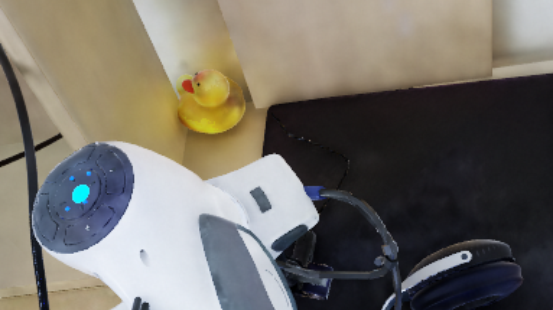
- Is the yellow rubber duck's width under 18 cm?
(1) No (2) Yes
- (2)
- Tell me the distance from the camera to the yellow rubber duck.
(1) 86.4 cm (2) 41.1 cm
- (1)
